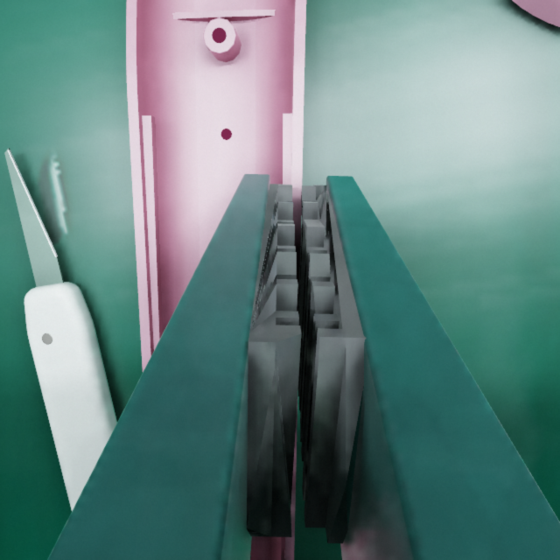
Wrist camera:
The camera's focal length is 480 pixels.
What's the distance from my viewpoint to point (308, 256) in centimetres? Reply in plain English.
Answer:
5.2 cm, roughly.
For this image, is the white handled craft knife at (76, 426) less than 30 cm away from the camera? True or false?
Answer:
true
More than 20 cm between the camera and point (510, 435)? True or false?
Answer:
false
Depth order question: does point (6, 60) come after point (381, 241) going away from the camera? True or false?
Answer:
true
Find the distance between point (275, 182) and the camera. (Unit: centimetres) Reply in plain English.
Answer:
Point (275, 182) sits about 8.4 cm away.
